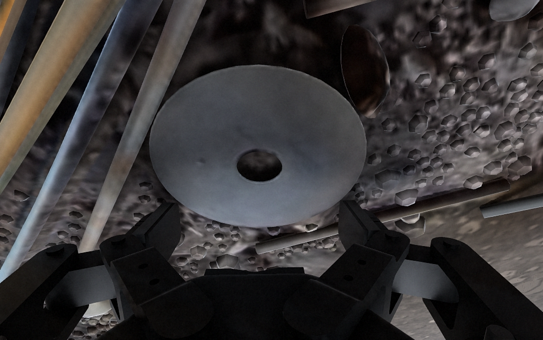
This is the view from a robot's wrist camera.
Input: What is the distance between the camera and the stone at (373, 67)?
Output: 9.1 cm
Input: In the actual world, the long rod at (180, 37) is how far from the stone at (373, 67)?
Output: 6.3 cm
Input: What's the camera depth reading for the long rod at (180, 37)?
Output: 8.3 cm
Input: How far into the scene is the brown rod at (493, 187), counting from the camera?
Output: 14.4 cm
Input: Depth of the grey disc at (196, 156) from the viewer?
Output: 11.6 cm
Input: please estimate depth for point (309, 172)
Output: 12.4 cm
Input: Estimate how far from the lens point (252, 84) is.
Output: 9.3 cm
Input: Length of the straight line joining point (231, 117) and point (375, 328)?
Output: 7.9 cm
